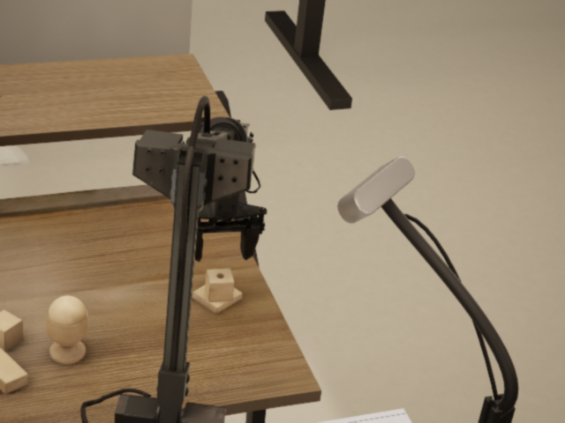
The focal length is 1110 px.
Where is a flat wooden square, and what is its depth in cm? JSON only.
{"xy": [201, 299], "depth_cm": 137.6}
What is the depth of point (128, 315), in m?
1.349
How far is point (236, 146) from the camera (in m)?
1.001
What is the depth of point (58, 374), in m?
1.251
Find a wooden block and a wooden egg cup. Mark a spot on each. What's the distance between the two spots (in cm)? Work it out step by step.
Wooden block: at (222, 283), depth: about 135.6 cm
Wooden egg cup: at (67, 343), depth: about 124.4 cm
Difference across the image: about 17.7 cm
Depth difference = 135.6 - 124.4 = 11.2 cm
Distance = sqrt(difference across the image^2 + depth difference^2) = sqrt(17.7^2 + 11.2^2) = 20.9 cm
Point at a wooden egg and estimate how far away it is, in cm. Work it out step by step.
Pixel: (70, 307)
Opposite edges: (48, 311), (85, 311)
Size in pixels = 85 - 48 = 37 px
Real size: about 4.0 cm
Depth = focal length * real size / size in pixels = 1110 * 4.0 / 37 = 120.0 cm
